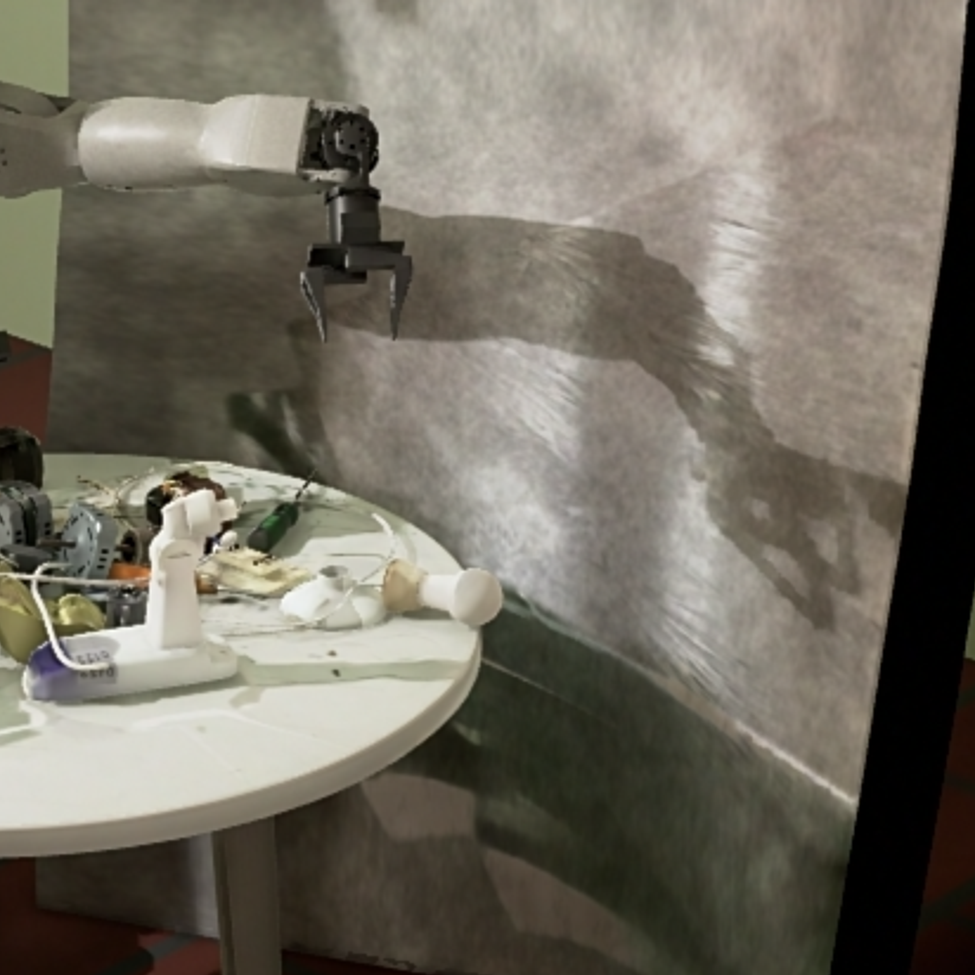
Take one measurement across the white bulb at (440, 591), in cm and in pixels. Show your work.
True size ≈ 13.0 cm
Edge pixels: (381, 584), (501, 600)
Size in pixels = sqrt((501 - 381)^2 + (600 - 584)^2) = 121 px
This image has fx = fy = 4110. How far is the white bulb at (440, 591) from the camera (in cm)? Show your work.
Distance from the camera = focal length * true size / size in pixels = 4110 * 13.0 / 121 = 441.6 cm
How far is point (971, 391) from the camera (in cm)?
466.9
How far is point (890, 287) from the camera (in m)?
4.566
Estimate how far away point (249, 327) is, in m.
4.854
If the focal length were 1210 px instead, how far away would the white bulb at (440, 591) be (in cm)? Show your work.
Distance from the camera = focal length * true size / size in pixels = 1210 * 13.0 / 121 = 130.0 cm
